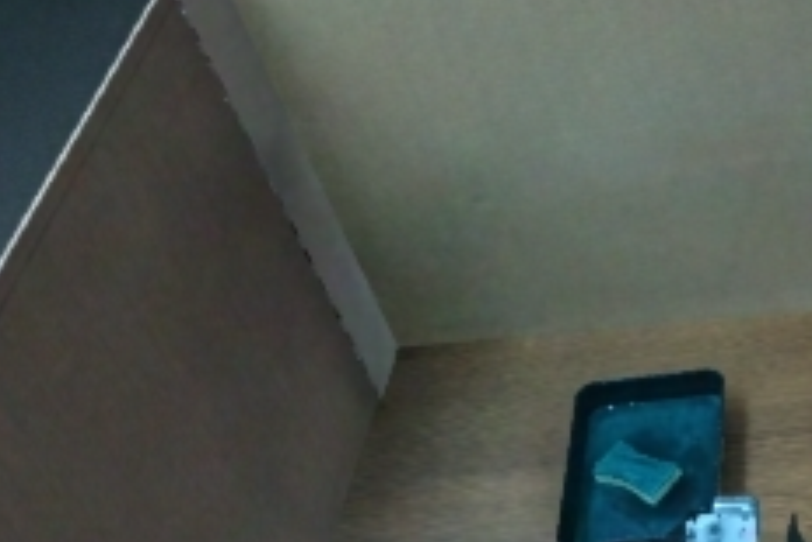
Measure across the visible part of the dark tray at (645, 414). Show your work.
Physical span: about 18.1 cm
Edge pixels: (567, 461), (721, 461)
Span in the image = 721 - 567 = 154 px
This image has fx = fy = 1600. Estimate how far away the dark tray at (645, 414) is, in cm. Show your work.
Depth = focal length * physical span / span in the image = 1600 * 18.1 / 154 = 188.1 cm
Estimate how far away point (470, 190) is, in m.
1.933
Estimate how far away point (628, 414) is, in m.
1.952
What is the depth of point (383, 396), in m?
2.096
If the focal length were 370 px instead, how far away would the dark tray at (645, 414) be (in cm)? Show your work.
Depth = focal length * physical span / span in the image = 370 * 18.1 / 154 = 43.5 cm
